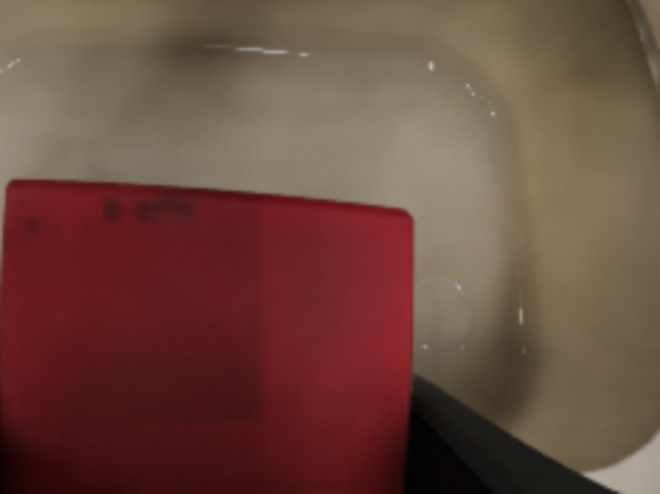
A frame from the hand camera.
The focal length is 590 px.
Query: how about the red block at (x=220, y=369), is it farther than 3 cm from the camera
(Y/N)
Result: Y
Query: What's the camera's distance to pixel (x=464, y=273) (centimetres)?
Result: approx. 29.7 cm
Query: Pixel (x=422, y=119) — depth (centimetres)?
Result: approx. 32.0 cm
